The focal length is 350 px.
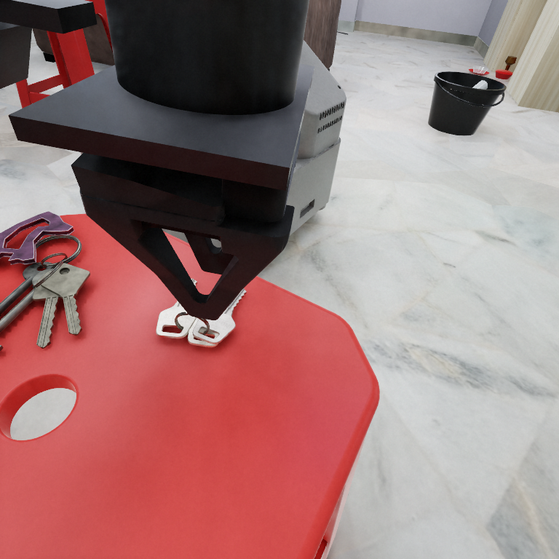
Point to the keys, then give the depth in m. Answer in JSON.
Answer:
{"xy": [71, 281], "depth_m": 0.215}

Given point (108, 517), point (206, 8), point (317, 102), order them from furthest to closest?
1. point (317, 102)
2. point (108, 517)
3. point (206, 8)

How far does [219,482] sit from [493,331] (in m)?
0.860

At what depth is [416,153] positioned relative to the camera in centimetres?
157.3

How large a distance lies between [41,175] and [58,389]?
0.867m

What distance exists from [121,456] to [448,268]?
1003 mm

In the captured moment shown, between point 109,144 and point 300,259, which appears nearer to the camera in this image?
point 109,144

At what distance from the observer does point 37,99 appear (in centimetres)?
137.8

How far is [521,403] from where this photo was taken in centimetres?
69.1

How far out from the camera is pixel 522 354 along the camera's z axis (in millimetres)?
782

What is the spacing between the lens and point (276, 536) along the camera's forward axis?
136 millimetres

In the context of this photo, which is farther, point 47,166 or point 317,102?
point 47,166

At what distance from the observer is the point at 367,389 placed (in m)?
0.187

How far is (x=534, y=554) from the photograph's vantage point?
0.511m

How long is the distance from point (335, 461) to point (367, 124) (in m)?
1.925

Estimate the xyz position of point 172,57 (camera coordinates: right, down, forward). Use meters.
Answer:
(-0.027, -0.056, 0.087)

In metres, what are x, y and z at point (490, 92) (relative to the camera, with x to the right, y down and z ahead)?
(0.978, -0.864, 1.621)

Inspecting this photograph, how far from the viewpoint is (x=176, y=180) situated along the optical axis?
0.368 feet
